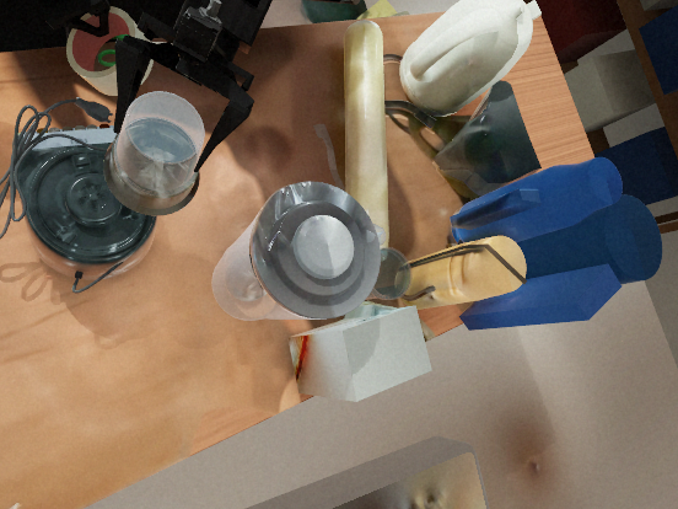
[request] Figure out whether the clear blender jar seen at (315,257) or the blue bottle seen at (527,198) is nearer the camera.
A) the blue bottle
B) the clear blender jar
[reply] B)
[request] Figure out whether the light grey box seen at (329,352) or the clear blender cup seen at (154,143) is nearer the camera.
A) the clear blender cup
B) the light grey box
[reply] A)
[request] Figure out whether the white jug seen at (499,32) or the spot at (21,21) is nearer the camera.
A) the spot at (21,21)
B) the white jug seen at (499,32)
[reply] B)
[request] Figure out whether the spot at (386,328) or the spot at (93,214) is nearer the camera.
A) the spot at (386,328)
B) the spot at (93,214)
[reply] B)
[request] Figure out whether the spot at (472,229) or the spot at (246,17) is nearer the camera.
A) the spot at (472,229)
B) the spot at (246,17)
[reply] B)
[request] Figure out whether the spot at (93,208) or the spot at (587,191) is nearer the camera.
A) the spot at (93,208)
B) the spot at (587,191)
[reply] A)
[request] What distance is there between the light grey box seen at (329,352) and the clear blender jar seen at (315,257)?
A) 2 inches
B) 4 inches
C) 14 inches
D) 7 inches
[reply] D)
